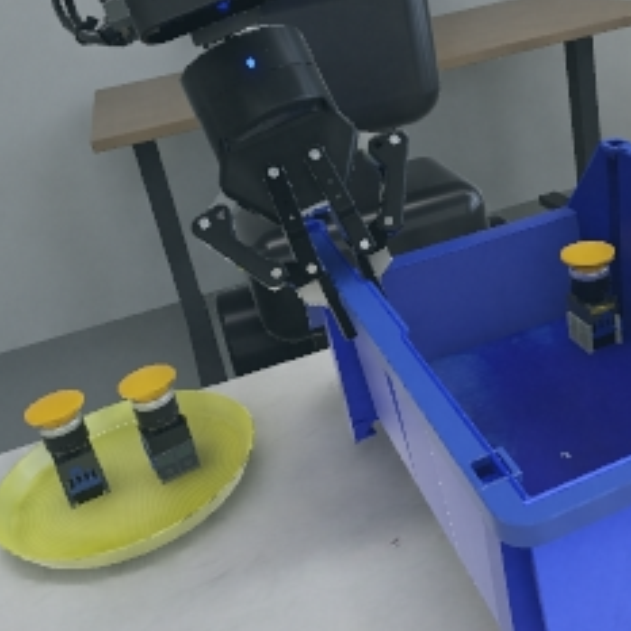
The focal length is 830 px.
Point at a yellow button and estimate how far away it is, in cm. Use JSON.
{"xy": [79, 467], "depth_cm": 57.9}
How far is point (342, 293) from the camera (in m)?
0.448
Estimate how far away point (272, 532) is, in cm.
53.5
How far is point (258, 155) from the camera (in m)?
0.461
